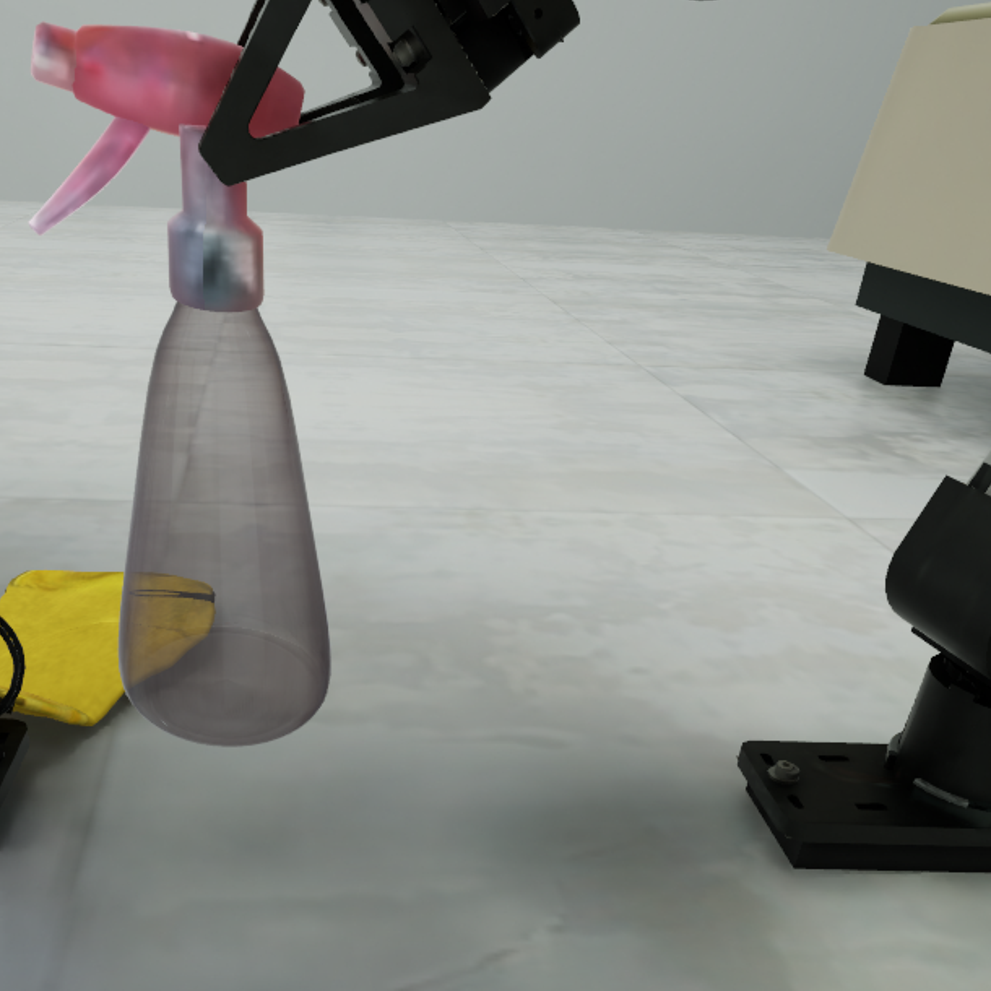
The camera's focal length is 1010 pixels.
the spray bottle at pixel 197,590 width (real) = 7cm
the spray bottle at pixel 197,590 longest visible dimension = 16cm
